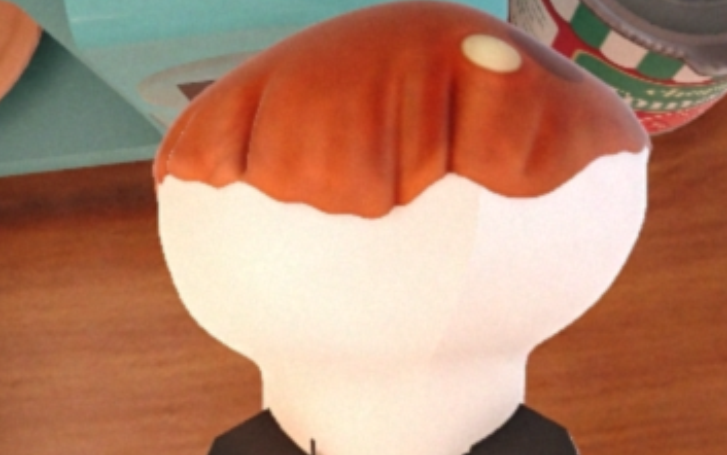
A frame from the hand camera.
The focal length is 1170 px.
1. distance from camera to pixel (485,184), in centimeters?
The camera is 10.4 centimeters from pixel (485,184).
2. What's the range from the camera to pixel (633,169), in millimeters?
Roughly 114 millimeters.
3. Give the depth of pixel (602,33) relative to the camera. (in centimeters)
I'd say 24.5 centimeters.
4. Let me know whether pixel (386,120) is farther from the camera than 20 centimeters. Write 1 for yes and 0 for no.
0
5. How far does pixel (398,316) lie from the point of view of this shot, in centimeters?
Looks like 10.9 centimeters.
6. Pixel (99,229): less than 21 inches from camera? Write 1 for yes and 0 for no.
1
